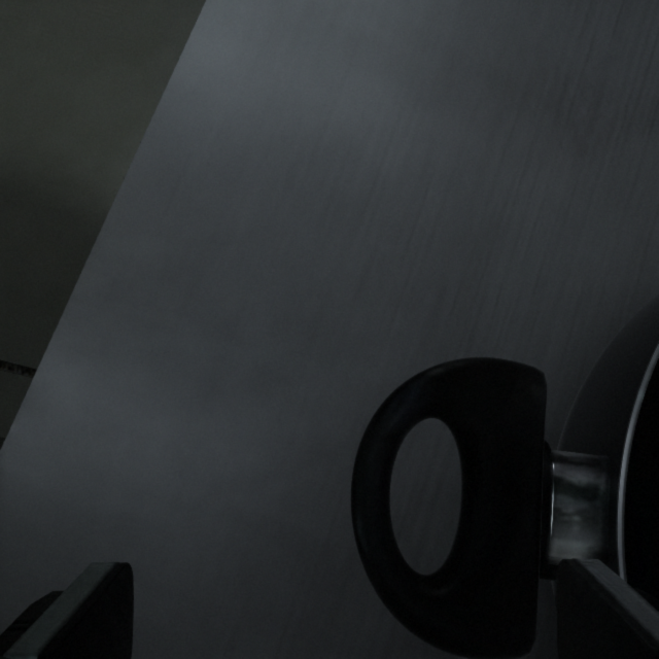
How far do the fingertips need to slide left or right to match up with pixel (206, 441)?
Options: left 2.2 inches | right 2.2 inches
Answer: left 2.2 inches
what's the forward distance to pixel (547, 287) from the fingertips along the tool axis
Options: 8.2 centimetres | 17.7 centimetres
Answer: 17.7 centimetres
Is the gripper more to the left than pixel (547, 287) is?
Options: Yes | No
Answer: Yes
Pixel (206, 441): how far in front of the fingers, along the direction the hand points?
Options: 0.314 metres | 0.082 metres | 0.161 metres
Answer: 0.161 metres
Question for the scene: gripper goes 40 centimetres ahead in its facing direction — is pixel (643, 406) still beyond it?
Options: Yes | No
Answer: No
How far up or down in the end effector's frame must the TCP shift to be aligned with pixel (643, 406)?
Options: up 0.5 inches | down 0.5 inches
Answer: up 0.5 inches
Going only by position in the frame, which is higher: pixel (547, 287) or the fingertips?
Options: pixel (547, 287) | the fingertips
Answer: pixel (547, 287)
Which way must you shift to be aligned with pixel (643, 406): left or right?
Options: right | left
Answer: right
